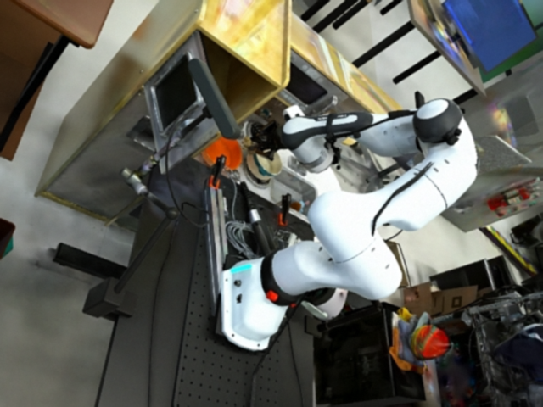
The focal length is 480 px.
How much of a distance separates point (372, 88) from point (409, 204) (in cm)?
83.7

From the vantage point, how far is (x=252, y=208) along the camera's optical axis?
133.7 cm

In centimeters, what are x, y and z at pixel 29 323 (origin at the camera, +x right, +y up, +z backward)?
(-78.3, -38.8, -154.1)

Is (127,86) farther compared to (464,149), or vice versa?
(127,86)

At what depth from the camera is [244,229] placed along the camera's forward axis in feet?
4.321

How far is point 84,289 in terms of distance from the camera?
1709 mm

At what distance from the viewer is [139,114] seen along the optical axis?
1.344 meters

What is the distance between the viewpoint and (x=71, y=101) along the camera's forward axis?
6.501 feet

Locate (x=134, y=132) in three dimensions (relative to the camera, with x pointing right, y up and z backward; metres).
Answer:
(-0.403, 0.208, -1.402)

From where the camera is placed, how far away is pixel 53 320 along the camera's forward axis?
1597 millimetres

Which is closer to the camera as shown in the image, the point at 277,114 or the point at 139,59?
the point at 139,59

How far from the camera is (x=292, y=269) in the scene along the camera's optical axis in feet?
3.411

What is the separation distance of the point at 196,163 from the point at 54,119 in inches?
35.29

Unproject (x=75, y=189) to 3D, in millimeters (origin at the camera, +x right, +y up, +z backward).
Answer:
(-689, 49, -1673)

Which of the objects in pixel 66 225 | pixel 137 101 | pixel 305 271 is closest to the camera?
pixel 305 271

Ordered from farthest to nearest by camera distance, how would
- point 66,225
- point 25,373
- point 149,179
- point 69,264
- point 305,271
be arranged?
point 66,225, point 69,264, point 25,373, point 149,179, point 305,271

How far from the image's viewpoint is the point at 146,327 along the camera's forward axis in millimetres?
1029

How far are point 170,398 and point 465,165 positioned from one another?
0.778 metres

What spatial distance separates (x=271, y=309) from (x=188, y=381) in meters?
0.240

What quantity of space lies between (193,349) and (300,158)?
0.575 m

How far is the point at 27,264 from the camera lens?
1.607m

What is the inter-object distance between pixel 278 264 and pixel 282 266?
0.051 ft

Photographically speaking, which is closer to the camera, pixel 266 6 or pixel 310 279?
pixel 310 279
